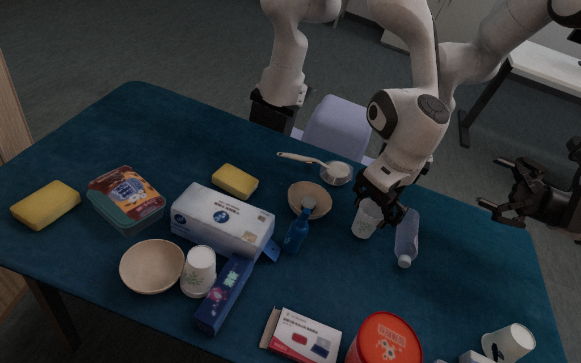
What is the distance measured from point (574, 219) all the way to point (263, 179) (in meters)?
0.70

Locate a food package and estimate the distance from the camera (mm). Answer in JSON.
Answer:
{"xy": [133, 186], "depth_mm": 759}

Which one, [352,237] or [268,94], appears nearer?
[352,237]

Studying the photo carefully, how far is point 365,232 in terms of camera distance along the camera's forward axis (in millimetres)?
888

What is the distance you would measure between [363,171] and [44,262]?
670mm

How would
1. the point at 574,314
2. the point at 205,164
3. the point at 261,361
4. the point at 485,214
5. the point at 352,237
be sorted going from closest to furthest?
the point at 261,361
the point at 352,237
the point at 205,164
the point at 485,214
the point at 574,314

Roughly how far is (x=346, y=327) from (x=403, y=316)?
0.481ft

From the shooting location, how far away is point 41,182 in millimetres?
816

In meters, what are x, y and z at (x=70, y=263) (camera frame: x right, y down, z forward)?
(-0.441, 0.164, 0.701)

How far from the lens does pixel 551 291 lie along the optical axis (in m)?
1.99

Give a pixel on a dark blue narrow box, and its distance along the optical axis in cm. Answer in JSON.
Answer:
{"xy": [209, 315], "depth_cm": 65.1}

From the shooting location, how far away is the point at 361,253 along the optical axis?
892mm

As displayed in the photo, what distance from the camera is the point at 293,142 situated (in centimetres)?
114.7

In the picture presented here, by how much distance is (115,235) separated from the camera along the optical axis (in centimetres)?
76.7

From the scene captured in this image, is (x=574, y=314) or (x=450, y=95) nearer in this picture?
(x=450, y=95)

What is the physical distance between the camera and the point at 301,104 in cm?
126.6

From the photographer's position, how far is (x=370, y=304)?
2.614 ft

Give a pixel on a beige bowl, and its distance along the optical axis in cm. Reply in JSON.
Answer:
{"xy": [161, 265], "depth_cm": 73.5}

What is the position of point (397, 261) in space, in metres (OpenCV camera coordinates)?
(0.275, 0.206, 0.901)

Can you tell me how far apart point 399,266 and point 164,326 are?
55.4 centimetres
